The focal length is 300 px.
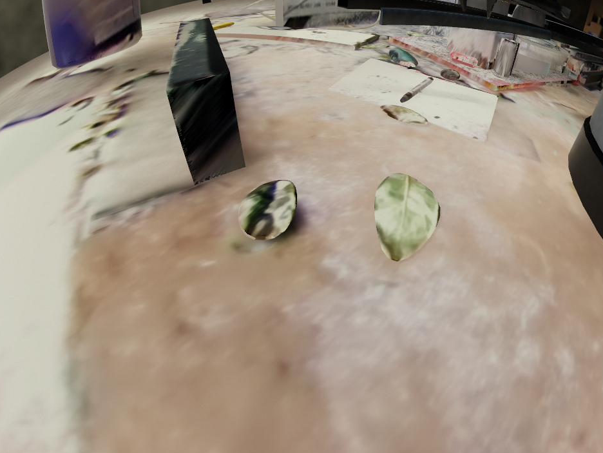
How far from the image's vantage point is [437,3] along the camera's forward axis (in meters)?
0.356

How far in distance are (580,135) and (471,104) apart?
0.695 ft

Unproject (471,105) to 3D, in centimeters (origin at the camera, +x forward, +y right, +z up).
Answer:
(38.2, 25.5, 18.3)

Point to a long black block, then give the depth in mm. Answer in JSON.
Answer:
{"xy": [201, 114], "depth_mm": 236}

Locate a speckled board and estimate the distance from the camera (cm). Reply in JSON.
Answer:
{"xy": [495, 82], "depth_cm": 43.9}

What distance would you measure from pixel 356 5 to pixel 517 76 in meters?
0.431

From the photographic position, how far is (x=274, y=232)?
0.746 feet

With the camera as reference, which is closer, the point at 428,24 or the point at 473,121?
the point at 473,121

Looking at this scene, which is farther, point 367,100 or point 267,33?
point 267,33

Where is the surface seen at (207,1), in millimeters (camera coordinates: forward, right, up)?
(1396, -596, 1308)

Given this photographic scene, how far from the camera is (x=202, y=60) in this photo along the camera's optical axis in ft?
0.822

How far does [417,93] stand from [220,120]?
0.307 metres

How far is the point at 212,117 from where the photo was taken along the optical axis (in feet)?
0.797

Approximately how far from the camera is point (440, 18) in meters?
0.372

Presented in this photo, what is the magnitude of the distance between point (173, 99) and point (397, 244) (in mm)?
210

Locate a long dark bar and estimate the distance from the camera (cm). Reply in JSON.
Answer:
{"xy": [440, 20], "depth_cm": 37.5}

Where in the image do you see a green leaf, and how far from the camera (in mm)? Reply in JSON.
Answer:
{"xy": [402, 210], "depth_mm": 241}

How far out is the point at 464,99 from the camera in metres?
0.395

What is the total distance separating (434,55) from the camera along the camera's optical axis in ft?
1.727

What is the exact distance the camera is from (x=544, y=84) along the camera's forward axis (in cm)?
49.3

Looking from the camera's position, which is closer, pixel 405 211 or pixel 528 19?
pixel 405 211

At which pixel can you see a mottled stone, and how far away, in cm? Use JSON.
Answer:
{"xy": [276, 215], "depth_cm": 23.3}
